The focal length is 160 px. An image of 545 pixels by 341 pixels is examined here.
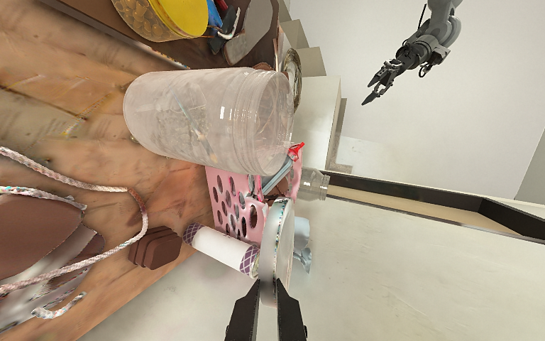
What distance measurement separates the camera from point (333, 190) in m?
1.389

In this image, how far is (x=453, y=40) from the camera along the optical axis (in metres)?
0.481

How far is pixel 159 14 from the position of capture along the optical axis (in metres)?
0.144

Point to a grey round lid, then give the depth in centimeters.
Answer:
(278, 224), 13.9 centimeters

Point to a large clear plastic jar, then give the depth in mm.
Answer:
(166, 103), 169 mm

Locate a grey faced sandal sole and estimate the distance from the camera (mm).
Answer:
(257, 13), 355 mm

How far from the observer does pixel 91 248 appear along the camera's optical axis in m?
0.198

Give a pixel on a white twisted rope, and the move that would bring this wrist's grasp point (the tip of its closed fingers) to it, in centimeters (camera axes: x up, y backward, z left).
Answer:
[38,168], offset (9.4, -1.5, 21.6)

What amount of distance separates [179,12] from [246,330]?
0.253m

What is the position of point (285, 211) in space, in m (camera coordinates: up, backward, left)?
(-0.040, -0.155, -0.013)

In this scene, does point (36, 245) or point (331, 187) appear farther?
point (331, 187)

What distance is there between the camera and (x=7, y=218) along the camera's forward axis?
13.2cm

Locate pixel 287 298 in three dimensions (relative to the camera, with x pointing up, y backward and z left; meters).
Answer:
(-0.082, -0.102, -0.009)

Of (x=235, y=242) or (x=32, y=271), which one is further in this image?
(x=235, y=242)

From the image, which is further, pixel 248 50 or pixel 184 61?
pixel 248 50

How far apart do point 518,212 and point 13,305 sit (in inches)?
71.49

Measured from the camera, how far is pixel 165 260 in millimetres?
250

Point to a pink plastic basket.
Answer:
(257, 231)

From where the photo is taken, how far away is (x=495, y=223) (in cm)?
99.5

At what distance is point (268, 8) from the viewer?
0.383m

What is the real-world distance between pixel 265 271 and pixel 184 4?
0.836 feet

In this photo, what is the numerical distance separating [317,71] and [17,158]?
76.23 inches
